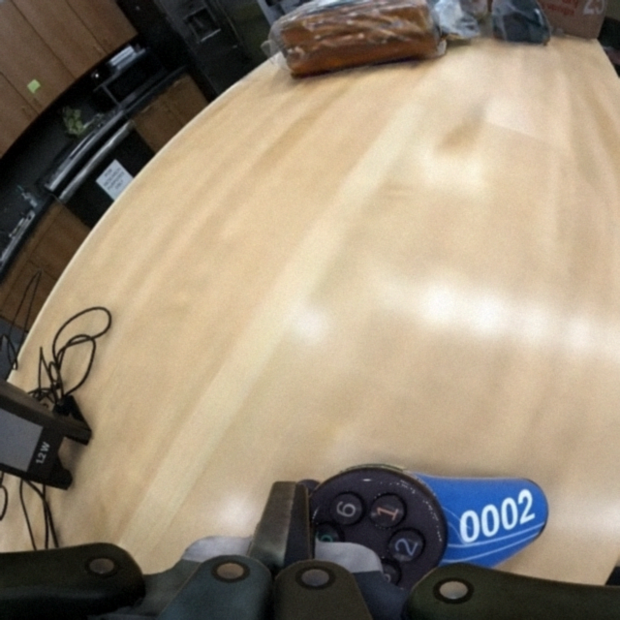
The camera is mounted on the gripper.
**How far is the coiled black cable at <39, 398> from me, looking through this camera? Reply in plain English.**
About 22.7 centimeters from the camera.

**which is deeper point <298, 289> or point <443, 340>
Reply in plain English.**
Point <298, 289> is further away.

**From where the camera sits, does point <424, 76> lie nearer than point <150, 449>? Yes or no?**
No

**How far back from the lens is point <431, 382>? Reply in plain English.**
Estimated at 13.1 centimeters.

**Give an estimate of the distance between point <298, 289> and the coiled black cable at <39, 398>. Reply in plain English.**
29.2 centimeters or so.

